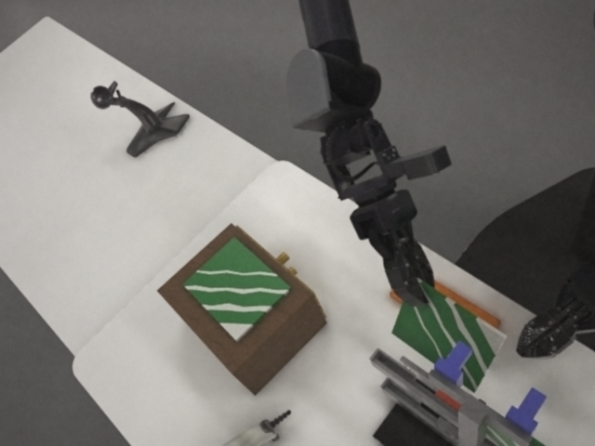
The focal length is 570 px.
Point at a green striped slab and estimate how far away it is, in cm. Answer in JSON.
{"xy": [250, 293], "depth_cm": 93.7}
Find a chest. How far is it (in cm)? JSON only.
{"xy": [259, 363], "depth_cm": 92.3}
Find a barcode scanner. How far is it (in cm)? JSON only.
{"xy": [248, 436], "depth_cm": 88.5}
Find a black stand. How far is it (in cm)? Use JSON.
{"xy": [146, 133], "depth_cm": 141.5}
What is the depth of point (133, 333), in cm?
110.1
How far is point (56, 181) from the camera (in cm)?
143.7
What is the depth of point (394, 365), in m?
0.784
